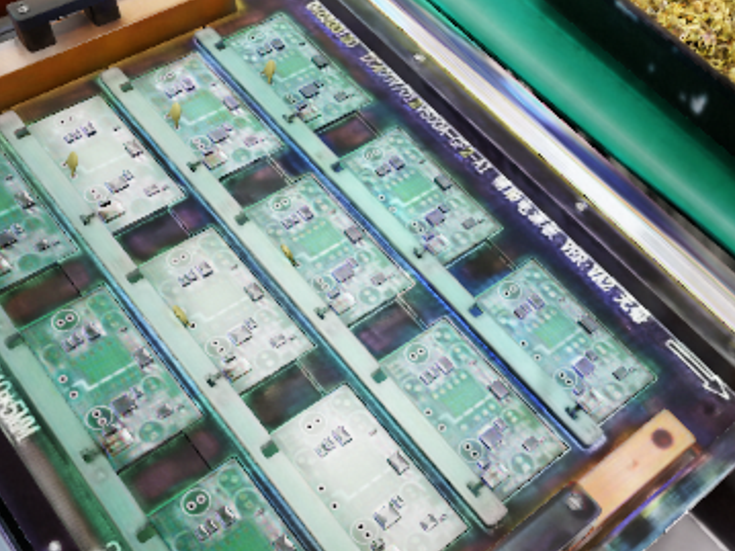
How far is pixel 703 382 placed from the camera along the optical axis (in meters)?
0.301

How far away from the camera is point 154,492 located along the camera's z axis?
0.927 ft

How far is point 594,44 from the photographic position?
399mm

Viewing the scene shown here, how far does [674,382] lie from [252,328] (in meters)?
0.154

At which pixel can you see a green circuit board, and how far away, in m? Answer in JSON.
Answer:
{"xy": [76, 347], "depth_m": 0.311}

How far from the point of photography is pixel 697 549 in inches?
14.50

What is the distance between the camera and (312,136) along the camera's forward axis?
1.195ft

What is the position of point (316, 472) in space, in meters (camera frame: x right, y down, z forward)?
(-0.016, 0.065, 0.283)

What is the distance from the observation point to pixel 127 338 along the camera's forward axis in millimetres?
313

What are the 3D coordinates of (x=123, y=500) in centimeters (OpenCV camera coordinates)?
(-7.4, 7.1, 27.5)

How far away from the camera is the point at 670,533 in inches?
14.69

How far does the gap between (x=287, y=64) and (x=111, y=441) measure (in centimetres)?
18.6

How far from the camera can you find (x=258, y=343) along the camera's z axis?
0.312m

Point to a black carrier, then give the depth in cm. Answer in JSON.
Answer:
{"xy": [549, 533], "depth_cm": 23.6}
